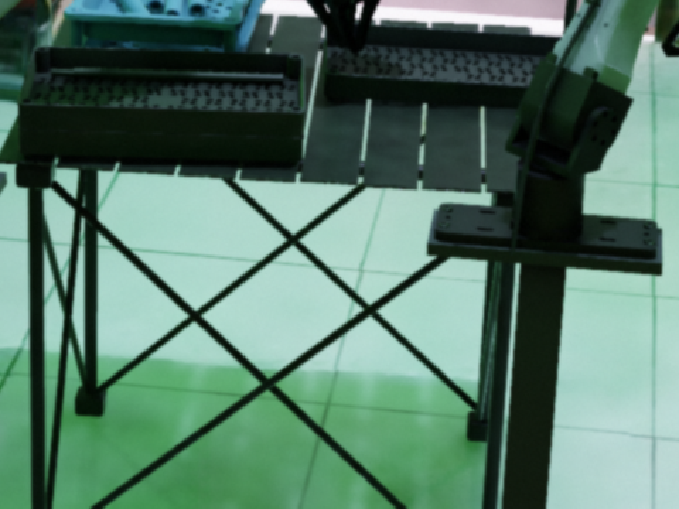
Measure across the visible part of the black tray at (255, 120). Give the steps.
Actual span ≈ 28.8 cm
Edges: (21, 87), (305, 95)
Span in pixels = sqrt((305 - 21)^2 + (95 - 87)^2) = 284 px
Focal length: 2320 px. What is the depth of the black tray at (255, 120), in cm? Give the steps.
Depth = focal length * actual span / span in pixels = 2320 * 28.8 / 284 = 235.3 cm
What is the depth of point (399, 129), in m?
2.374
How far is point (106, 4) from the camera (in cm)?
254.9
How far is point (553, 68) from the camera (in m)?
2.065
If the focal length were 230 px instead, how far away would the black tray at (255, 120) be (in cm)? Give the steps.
Depth = focal length * actual span / span in pixels = 230 * 28.8 / 284 = 23.3 cm
